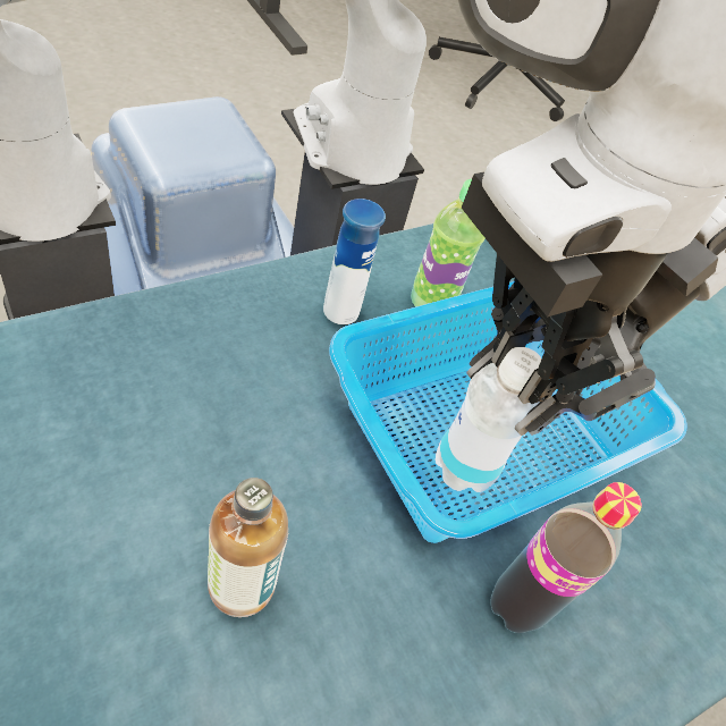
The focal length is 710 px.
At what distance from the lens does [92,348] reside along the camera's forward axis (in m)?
0.832

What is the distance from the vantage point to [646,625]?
0.745 metres

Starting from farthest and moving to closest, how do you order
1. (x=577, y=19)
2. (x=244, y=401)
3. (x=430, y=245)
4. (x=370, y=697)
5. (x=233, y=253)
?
1. (x=233, y=253)
2. (x=430, y=245)
3. (x=244, y=401)
4. (x=370, y=697)
5. (x=577, y=19)

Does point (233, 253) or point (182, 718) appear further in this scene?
point (233, 253)

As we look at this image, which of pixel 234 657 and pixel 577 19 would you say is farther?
pixel 234 657

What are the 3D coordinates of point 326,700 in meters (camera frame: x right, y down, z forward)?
(-0.033, 0.306, 0.642)

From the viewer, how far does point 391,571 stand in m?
0.730

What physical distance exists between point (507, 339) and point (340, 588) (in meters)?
0.332

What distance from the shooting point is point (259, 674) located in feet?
2.116

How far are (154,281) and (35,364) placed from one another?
34.1 cm

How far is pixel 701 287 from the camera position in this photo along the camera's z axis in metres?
0.523

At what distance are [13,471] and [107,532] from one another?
0.120 metres

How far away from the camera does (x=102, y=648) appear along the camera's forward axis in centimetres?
63.4

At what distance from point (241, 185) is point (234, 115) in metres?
0.145

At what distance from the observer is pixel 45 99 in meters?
0.804

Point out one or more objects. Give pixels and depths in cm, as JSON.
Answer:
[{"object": "brown tea bottle", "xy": [231, 554], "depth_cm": 55.9}, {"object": "blue basket", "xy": [666, 424], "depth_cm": 80.0}, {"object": "clear water bottle", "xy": [498, 405], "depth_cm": 53.8}, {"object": "cola bottle", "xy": [537, 582], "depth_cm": 62.5}]

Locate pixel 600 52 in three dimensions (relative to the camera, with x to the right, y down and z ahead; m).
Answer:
(0.108, -0.141, 0.321)

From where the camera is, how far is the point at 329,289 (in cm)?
89.4
